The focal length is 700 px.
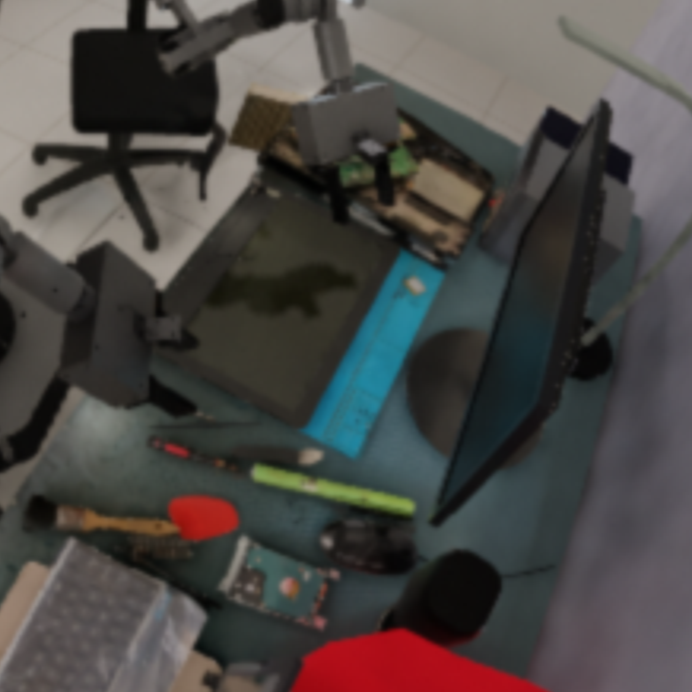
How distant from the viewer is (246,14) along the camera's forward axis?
916 mm

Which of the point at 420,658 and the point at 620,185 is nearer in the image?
the point at 420,658

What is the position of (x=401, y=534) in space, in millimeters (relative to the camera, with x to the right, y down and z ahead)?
(68, 230, 831)

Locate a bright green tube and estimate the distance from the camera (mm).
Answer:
(392, 509), 858 mm

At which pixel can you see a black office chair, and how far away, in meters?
(112, 106), 1.690 meters

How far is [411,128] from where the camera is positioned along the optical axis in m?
1.23

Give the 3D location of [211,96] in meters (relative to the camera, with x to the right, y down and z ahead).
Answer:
(-0.359, -0.677, 1.792)

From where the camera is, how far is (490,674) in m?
0.59

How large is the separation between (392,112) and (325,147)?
12.1 centimetres

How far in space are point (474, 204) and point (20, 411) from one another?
0.96 m

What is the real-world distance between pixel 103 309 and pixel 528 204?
679 mm

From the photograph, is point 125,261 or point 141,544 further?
point 141,544

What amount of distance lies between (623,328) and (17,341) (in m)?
1.21

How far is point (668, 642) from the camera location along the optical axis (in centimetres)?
56.4

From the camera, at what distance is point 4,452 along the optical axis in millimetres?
1355

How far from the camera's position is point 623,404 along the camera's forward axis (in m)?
0.99

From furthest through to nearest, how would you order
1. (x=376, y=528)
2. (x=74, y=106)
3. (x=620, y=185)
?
1. (x=74, y=106)
2. (x=620, y=185)
3. (x=376, y=528)

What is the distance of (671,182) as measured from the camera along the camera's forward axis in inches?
50.26

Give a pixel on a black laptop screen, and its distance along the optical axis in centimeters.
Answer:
[252, 334], 93.9 centimeters

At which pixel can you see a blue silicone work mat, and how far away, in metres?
[388,347], 0.996 metres

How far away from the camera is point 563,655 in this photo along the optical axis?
74.2 cm
